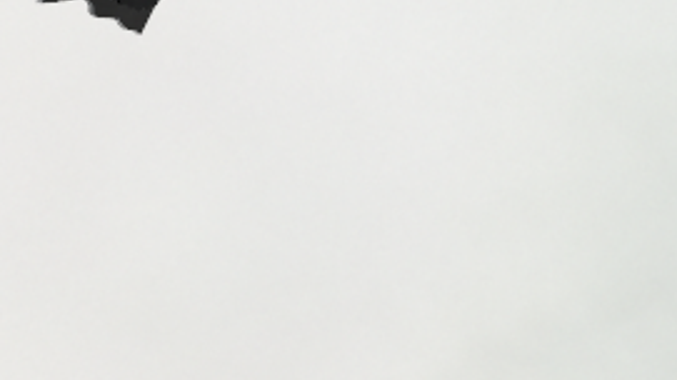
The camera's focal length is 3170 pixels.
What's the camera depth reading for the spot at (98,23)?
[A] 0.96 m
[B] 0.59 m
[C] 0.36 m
B
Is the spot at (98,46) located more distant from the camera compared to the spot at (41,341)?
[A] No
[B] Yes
B
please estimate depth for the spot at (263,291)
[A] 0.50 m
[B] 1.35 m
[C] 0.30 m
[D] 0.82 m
A
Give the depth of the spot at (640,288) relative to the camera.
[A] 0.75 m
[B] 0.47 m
B
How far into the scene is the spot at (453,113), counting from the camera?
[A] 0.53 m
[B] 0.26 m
A
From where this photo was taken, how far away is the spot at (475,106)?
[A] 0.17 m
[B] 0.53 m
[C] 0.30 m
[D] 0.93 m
B
